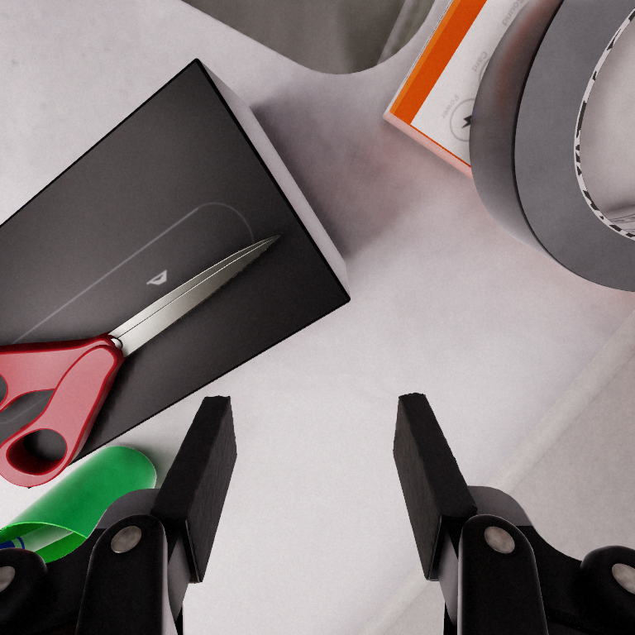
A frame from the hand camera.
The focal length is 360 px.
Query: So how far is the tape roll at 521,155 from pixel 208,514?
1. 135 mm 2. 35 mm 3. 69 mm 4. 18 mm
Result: 1
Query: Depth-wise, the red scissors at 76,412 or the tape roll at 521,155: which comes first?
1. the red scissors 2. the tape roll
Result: 2
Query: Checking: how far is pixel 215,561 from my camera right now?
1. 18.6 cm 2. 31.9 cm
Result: 2
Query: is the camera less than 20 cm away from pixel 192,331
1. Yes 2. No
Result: 1
